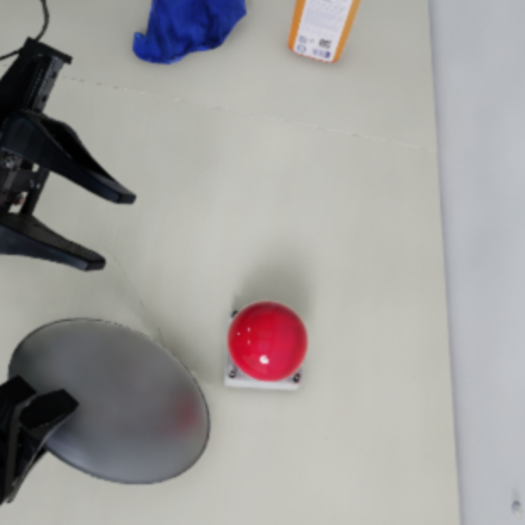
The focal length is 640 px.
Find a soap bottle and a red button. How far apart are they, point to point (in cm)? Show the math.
Soap bottle: pixel (330, 24), depth ≈ 96.4 cm
Red button: pixel (264, 335), depth ≈ 66.5 cm
Gap across the image ≈ 41.8 cm
Depth gap = 96.4 − 66.5 = 29.9 cm
Total distance = √(gap across the image² + depth gap²) = √(41.8² + 29.9²) = 51.4 cm
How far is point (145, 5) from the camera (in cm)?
101.0
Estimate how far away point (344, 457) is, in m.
0.688
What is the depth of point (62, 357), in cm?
58.7
